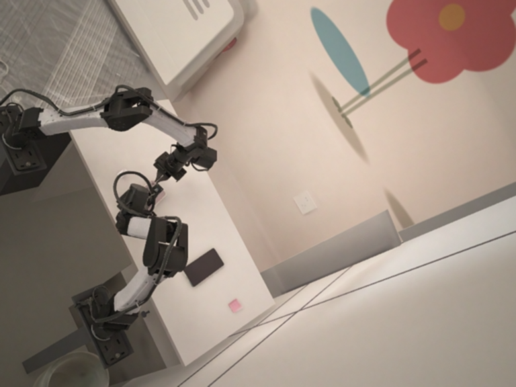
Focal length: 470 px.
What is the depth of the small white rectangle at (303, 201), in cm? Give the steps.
True size ≈ 8.7 cm
Opposite edges: (299, 193), (309, 210)
Size in pixels = √((309 − 299)² + (210 − 193)²) = 20 px
Distance from the camera = focal length × true size ÷ size in pixels = 470 × 8.7 ÷ 20 = 204.4 cm
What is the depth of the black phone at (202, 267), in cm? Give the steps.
True size ≈ 7.4 cm
Opposite edges: (197, 258), (208, 276)
Size in pixels = √((208 − 197)² + (276 − 258)²) = 21 px
Distance from the camera = focal length × true size ÷ size in pixels = 470 × 7.4 ÷ 21 = 165.6 cm
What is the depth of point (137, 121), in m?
1.28
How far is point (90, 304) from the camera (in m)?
1.27
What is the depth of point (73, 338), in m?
1.45
